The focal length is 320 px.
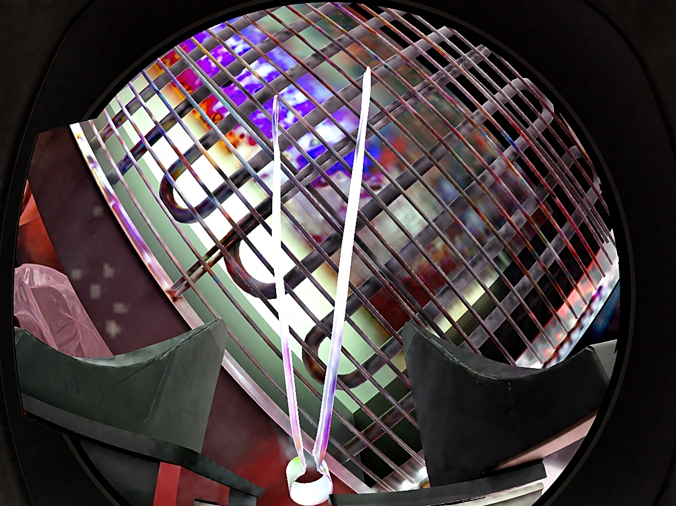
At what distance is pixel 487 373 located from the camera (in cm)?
7.3

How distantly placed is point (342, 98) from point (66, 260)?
0.27m

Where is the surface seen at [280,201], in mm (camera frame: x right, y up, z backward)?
(-38, 34, -209)

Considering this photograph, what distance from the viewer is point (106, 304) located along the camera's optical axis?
0.679 ft

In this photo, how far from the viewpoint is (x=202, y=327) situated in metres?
0.12

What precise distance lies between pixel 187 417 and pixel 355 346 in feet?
0.95

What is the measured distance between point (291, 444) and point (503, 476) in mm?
179

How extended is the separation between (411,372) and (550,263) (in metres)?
0.18

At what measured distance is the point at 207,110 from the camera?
39.4 cm

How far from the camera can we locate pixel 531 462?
6.5 centimetres

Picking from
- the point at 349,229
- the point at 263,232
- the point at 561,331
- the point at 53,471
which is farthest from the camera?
the point at 263,232

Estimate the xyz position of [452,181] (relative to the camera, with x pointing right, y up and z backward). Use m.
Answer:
(0.080, 0.050, -0.213)

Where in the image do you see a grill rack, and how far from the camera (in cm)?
(573, 333), 20.8 cm

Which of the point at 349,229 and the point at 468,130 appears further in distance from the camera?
the point at 468,130

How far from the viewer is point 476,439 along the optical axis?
0.233ft

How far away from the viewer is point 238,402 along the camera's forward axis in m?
0.20

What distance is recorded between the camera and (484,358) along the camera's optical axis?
90mm

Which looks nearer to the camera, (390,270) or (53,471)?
(53,471)
